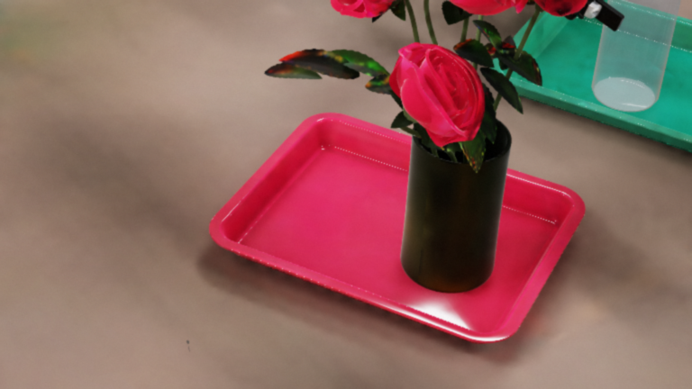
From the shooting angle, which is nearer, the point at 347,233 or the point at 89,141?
the point at 347,233

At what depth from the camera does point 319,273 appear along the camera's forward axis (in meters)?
1.312

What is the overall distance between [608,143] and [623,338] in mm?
323

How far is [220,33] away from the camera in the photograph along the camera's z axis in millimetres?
1710

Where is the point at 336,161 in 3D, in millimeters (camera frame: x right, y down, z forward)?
(-11, -37, 1503)

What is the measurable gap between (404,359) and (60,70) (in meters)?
0.616

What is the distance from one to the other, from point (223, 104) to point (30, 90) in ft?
0.752

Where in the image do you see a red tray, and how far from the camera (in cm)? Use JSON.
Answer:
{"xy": [337, 198], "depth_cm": 145.1}

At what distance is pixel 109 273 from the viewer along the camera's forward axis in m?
1.345

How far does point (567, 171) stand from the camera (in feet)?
4.962

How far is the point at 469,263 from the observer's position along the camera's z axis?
131.6cm

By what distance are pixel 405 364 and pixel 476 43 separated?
0.305 m

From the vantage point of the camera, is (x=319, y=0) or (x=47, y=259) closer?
(x=47, y=259)

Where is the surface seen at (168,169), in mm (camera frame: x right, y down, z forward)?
(-195, -27, 1483)

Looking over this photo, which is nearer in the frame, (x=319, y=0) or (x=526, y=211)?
(x=526, y=211)

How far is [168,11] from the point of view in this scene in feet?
5.733

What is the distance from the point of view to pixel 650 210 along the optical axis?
4.803 feet

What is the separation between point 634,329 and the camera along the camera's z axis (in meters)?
1.315
